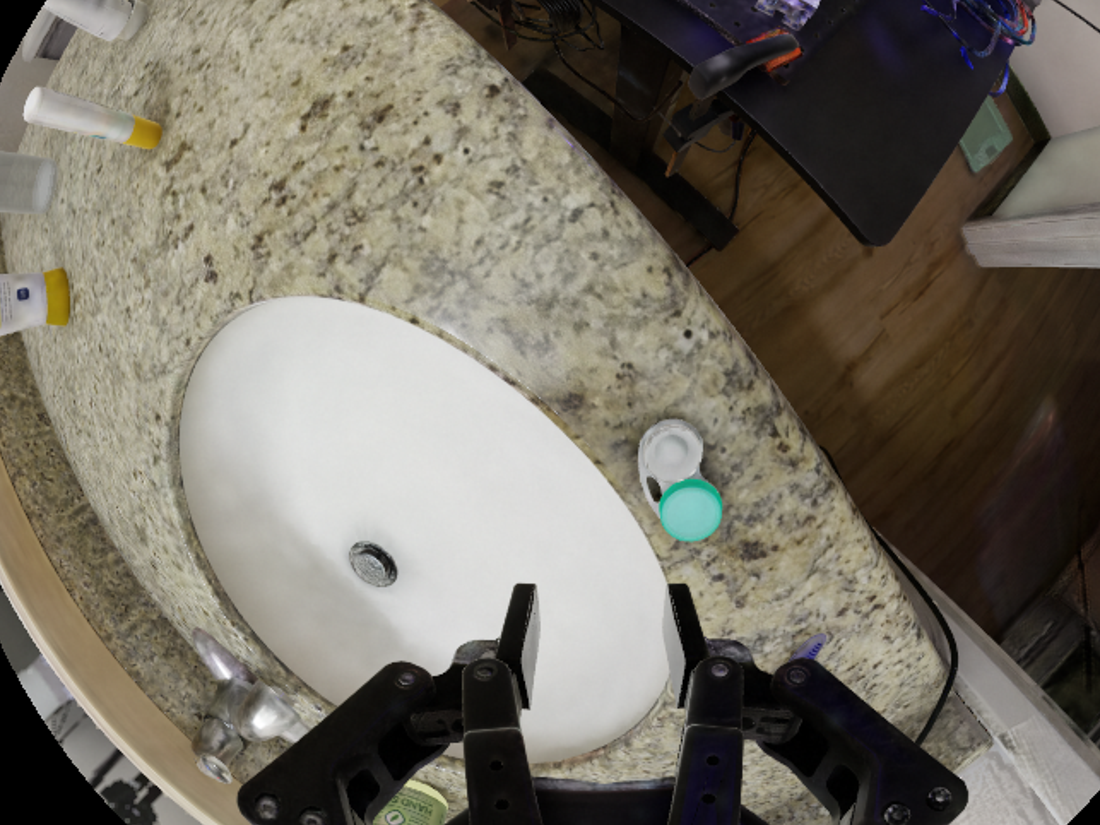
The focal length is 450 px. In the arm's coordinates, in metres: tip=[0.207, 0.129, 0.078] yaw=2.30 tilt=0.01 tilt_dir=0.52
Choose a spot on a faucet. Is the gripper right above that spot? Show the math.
Faucet: pixel (250, 714)
Spot straight below the gripper: (600, 459)
Error right in the image: about -0.233 m
Error up in the image: about -0.160 m
Image right, in the arm's axes = (cos(yaw), sin(yaw)) = (cos(2.30), sin(2.30)) = (-0.666, 0.746)
Image up, in the arm's axes = (-sin(yaw), cos(yaw)) = (-0.746, -0.666)
Move = error right * image right + error up * image up = -0.233 * (-0.666, 0.746) + (-0.160) * (-0.746, -0.666) = (0.275, -0.067) m
Target = tip + move = (0.207, 0.129) + (0.275, -0.067) = (0.482, 0.062) m
Length of the move = sqrt(0.275^2 + (-0.067)^2) = 0.283 m
Lined up (within 0.02 m)? 0.283 >= 0.02, so no
